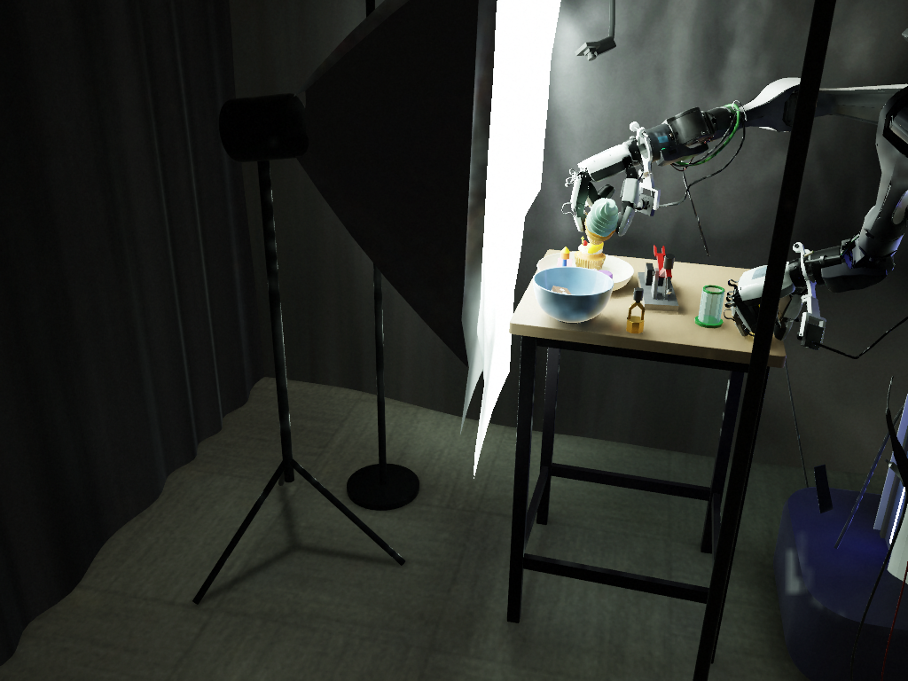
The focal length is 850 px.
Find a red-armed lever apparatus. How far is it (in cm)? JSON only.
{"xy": [663, 296], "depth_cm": 164.8}
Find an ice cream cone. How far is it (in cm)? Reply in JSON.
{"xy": [598, 226], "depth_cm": 147.4}
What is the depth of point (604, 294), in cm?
151.1
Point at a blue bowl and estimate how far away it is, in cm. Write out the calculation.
Position in the image: (594, 299)
Endpoints: (535, 295), (610, 295)
Size in the image = 610 − 535 = 75 px
Real size ≈ 13.5 cm
Distance from the camera = focal length × real size ÷ size in the image = 850 × 13.5 ÷ 75 = 153.0 cm
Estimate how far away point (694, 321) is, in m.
1.58
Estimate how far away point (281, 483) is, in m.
2.31
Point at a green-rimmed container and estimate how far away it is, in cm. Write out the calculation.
Position in the image: (713, 293)
Endpoints: (708, 327), (712, 285)
Size in the image = √((712 − 708)² + (327 − 285)²) = 42 px
Real size ≈ 8.0 cm
Distance from the camera = focal length × real size ÷ size in the image = 850 × 8.0 ÷ 42 = 161.9 cm
